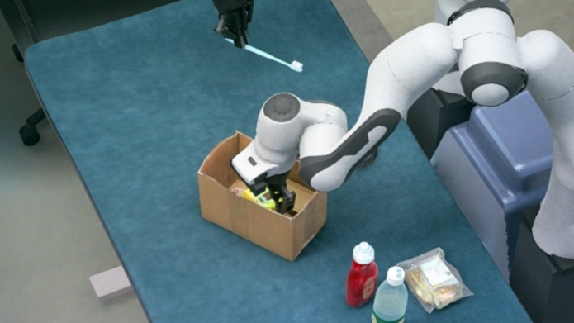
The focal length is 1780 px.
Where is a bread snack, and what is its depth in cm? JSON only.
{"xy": [429, 277], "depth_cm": 362.7}
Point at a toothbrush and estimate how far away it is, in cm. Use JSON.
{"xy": [294, 67], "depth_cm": 380.7}
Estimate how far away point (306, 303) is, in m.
3.643
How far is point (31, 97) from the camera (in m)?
5.012
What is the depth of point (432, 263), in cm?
364.9
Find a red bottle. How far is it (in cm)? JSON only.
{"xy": [367, 282], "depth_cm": 357.9}
